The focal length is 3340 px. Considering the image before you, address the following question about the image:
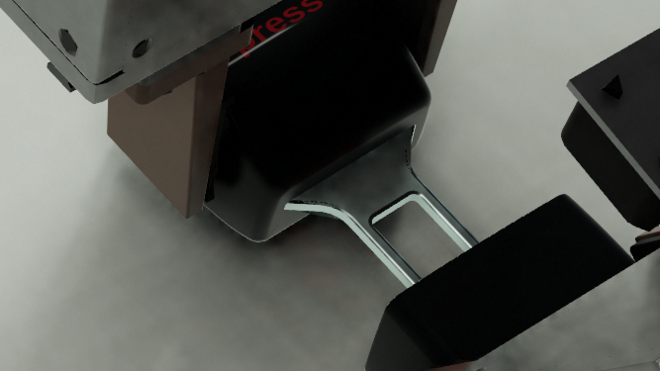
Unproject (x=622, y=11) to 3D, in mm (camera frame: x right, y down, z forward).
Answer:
(65, -39, 741)

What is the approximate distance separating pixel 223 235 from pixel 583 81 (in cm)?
13.2

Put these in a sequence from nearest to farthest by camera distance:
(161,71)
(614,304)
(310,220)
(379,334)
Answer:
(614,304) < (161,71) < (379,334) < (310,220)

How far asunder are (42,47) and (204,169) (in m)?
0.073

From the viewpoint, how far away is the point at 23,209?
689 mm

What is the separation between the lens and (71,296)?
26.70 inches

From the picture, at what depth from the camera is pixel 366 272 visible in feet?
2.265

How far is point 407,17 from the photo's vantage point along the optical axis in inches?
27.27

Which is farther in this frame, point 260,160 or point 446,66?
point 446,66

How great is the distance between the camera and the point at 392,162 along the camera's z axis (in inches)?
27.06

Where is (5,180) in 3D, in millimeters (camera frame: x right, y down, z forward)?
(-67, -1, 693)

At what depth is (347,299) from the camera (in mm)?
686

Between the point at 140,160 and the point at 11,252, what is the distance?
3.2cm

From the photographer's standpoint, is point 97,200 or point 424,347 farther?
point 97,200

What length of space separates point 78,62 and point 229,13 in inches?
1.23

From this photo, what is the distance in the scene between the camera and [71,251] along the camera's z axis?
68.5 centimetres

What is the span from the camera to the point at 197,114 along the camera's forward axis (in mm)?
647

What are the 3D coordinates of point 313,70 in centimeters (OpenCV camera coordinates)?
(-0.3, -2.3, 67.9)

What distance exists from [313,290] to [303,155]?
0.100 feet

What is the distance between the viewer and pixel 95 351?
67.1cm

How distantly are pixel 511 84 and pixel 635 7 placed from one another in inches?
1.49

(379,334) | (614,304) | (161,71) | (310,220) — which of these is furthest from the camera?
(310,220)

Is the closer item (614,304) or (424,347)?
(614,304)
